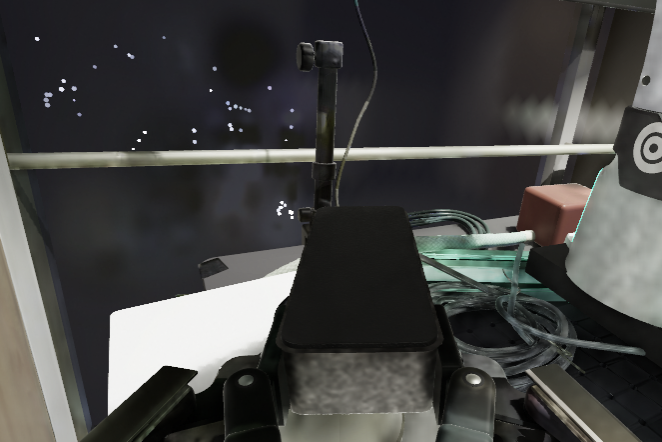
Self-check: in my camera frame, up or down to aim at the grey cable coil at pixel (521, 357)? Down.
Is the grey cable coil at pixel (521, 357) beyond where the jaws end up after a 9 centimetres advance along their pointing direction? Yes.
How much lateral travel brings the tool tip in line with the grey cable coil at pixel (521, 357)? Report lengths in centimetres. Right by 11.7 centimetres.
